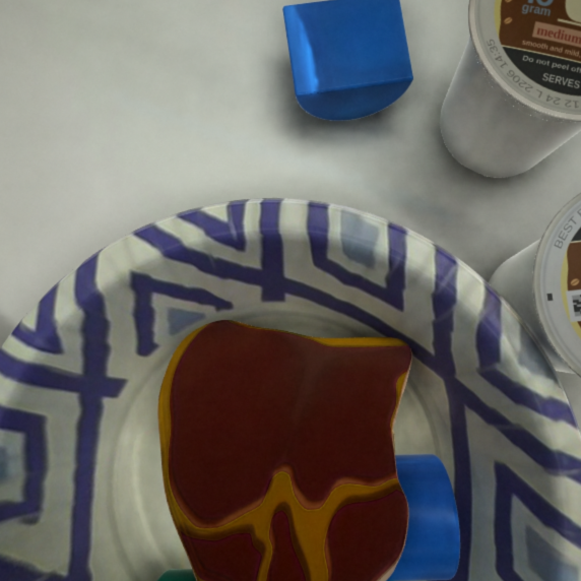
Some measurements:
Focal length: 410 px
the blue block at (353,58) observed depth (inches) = 5.0
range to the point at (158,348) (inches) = 4.8
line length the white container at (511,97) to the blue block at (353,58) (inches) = 2.0
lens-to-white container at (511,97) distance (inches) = 3.7
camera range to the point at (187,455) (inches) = 3.6
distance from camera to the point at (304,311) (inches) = 4.9
